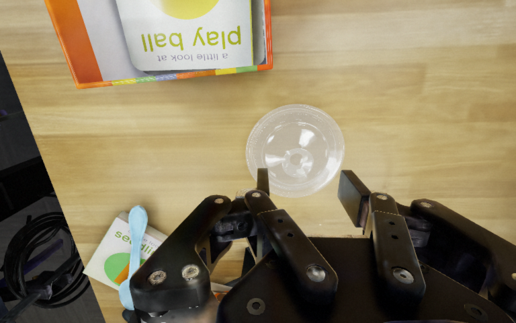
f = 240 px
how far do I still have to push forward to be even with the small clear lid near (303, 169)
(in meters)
0.035 meters
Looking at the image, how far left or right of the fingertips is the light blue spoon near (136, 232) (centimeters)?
Left: 16.5 centimeters
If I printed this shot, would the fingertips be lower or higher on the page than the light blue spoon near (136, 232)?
Higher
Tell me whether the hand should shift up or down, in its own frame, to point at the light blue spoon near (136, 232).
Down
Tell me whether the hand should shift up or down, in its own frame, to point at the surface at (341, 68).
Up
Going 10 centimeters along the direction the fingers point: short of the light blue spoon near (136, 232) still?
Nope
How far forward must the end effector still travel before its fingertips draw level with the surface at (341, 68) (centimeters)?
6.9 centimeters
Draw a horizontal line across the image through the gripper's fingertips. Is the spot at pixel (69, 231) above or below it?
Below
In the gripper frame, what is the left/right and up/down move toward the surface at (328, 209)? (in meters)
Right: 0.043 meters; down: 0.069 meters
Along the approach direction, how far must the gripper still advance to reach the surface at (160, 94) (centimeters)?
7.0 centimeters
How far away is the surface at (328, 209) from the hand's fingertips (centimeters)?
10.7 centimeters
